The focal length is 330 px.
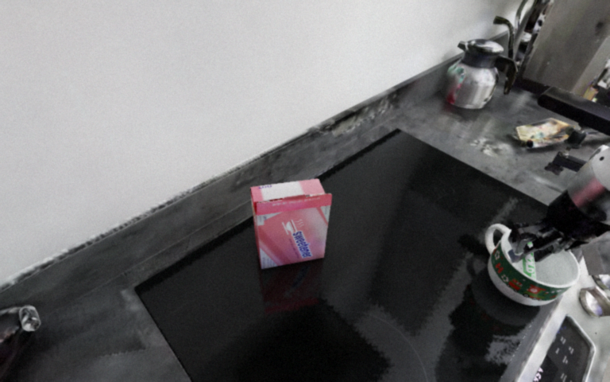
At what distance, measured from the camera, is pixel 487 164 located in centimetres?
89.4

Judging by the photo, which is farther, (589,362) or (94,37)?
(589,362)

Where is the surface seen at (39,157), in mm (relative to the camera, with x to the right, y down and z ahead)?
(-350, -45, 437)

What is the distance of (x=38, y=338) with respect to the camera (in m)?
0.52

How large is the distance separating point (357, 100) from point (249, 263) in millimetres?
533

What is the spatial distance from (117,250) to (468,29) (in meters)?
1.26

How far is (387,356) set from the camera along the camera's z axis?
517 millimetres

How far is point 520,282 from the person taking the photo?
0.54m

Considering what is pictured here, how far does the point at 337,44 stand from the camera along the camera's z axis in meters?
0.73

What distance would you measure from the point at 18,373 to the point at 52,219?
229mm

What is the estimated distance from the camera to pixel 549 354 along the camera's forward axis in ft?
1.79

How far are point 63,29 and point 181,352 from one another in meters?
0.46

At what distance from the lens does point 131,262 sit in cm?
61.0

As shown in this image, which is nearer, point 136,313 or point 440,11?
point 136,313

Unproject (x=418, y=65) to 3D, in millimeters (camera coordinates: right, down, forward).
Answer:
(359, -394, 1042)

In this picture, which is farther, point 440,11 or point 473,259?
point 440,11

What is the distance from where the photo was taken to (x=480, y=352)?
1.729 ft
